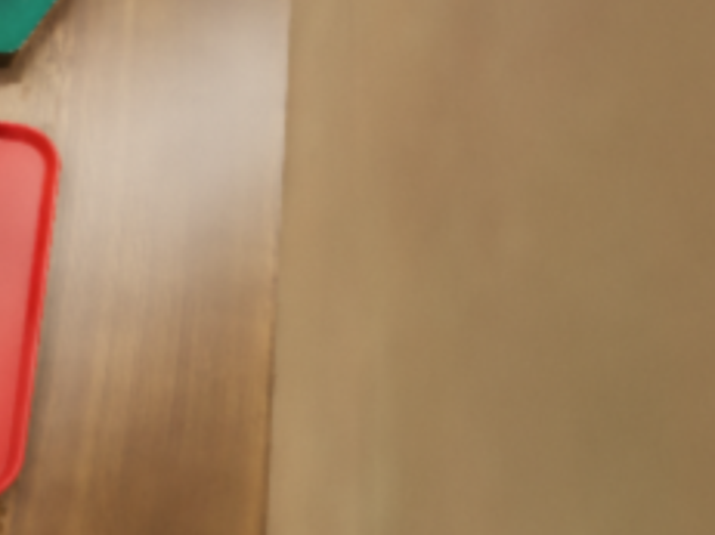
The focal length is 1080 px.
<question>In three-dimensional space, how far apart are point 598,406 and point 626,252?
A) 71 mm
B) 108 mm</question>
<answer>A)</answer>
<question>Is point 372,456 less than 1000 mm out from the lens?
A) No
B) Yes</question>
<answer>B)</answer>
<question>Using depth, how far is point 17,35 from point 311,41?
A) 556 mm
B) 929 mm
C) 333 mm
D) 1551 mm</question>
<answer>C)</answer>
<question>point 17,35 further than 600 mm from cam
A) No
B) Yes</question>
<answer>B)</answer>
